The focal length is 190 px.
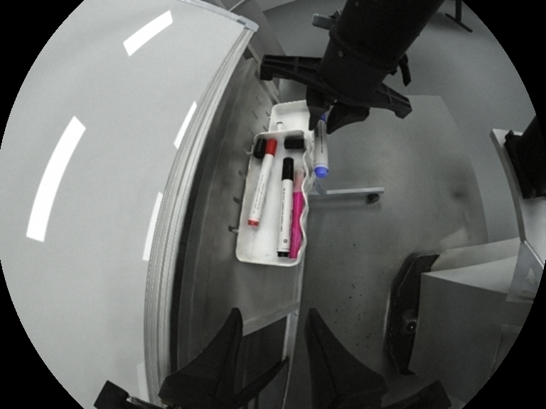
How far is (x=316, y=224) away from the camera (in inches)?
35.28

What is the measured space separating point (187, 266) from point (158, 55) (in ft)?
0.718

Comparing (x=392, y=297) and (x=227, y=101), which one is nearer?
(x=227, y=101)

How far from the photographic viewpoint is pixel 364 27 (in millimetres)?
75

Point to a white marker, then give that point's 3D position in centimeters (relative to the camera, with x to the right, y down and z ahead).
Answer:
[287,209], at (1.9, 0.6, 24.9)

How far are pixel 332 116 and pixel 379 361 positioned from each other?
3.088 feet

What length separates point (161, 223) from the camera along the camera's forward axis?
0.111m

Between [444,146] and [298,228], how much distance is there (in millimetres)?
1067

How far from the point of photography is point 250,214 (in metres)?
0.262

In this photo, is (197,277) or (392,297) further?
(392,297)

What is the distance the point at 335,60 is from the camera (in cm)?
11.3

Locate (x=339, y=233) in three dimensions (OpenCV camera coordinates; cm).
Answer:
(30.4, 13.2, 83.5)

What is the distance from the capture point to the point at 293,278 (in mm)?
444

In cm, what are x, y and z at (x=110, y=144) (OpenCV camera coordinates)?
(-11.6, -4.3, 9.8)

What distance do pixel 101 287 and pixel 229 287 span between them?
164mm

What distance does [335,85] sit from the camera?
0.440 feet

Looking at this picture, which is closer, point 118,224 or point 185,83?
point 118,224

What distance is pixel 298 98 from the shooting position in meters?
1.247
